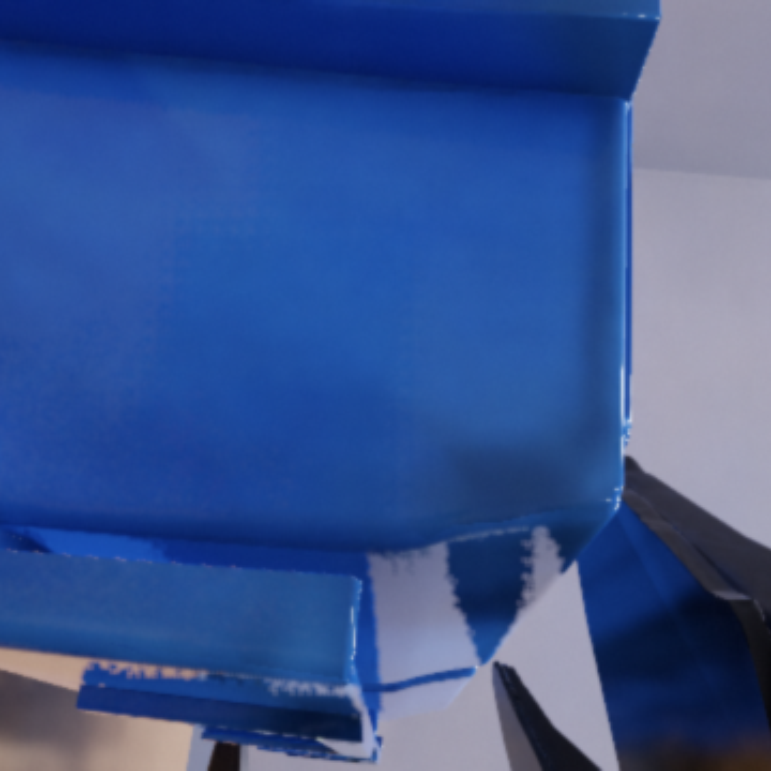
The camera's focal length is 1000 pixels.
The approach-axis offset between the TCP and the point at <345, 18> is 0.5 centimetres.
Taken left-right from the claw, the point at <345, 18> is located 0.7 centimetres to the right.
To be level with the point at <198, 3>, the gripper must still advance 0.7 centimetres.
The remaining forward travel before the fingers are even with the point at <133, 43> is 1.0 centimetres.
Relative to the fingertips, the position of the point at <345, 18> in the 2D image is higher.
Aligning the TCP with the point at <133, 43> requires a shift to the left.
